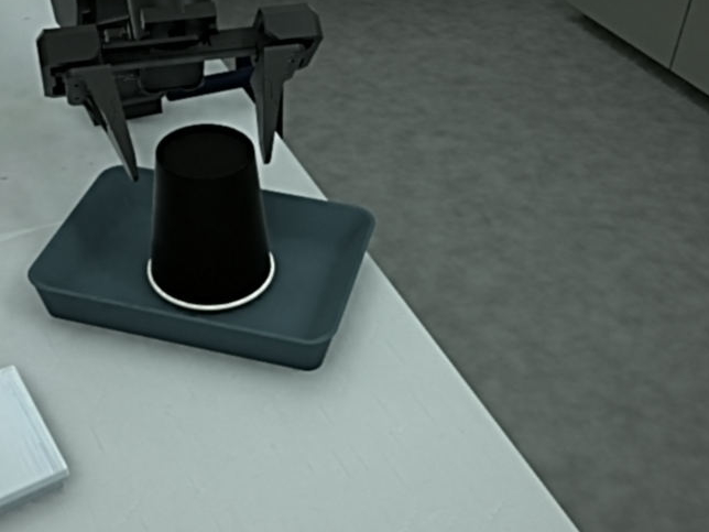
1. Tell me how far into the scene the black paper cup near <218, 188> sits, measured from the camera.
It's 61.6 centimetres away.
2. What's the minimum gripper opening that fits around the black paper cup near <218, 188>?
Roughly 7.4 centimetres.
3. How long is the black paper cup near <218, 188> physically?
About 12.4 centimetres, I think.
